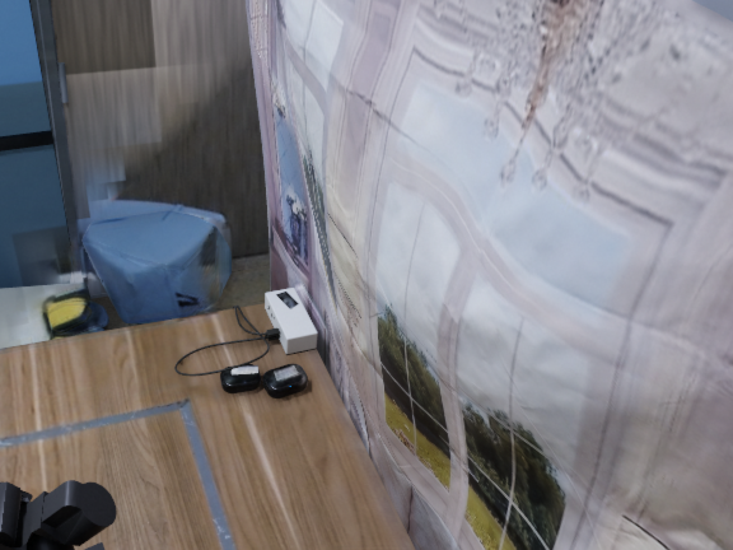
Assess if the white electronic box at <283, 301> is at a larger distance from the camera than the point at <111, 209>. No.
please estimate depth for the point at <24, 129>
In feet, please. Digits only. 7.7
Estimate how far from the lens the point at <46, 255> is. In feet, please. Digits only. 8.6
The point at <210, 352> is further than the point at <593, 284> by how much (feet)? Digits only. 2.7
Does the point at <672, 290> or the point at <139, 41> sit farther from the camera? point at <139, 41>
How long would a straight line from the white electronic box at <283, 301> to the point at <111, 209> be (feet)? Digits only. 4.4
